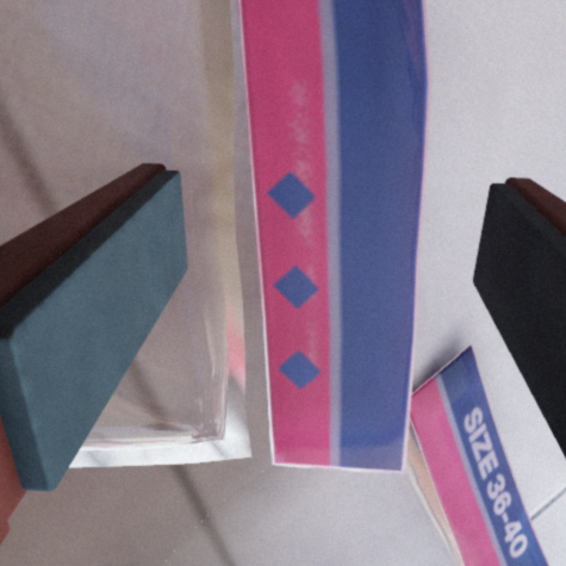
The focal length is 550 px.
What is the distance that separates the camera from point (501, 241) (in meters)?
0.09

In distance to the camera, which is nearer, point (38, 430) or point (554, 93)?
point (38, 430)

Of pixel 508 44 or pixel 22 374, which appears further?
pixel 508 44

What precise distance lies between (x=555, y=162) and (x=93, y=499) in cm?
23.0

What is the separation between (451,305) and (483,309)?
0.071 ft

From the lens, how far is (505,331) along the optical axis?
0.08 m

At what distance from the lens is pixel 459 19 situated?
0.651ft

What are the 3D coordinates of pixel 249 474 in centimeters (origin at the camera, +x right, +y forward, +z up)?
(-1.3, 20.7, -7.3)

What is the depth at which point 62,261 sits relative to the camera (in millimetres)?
63

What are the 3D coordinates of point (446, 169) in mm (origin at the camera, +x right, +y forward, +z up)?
(63, 214, 43)

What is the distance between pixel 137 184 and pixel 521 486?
0.990ft

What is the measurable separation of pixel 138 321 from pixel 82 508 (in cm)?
12.5

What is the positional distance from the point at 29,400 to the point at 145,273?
35mm

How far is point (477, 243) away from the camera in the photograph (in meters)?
0.23

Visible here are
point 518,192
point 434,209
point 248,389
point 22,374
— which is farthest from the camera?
point 434,209

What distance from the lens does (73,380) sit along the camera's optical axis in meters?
0.06

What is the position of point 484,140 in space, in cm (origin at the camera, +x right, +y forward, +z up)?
(8.0, 22.0, 5.6)

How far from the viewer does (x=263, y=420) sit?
0.668 ft

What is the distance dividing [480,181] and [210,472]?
0.510 ft

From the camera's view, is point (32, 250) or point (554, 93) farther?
point (554, 93)

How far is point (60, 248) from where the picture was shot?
0.06 metres

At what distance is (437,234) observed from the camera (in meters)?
0.22

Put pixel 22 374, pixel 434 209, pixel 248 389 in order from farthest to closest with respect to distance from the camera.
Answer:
1. pixel 434 209
2. pixel 248 389
3. pixel 22 374
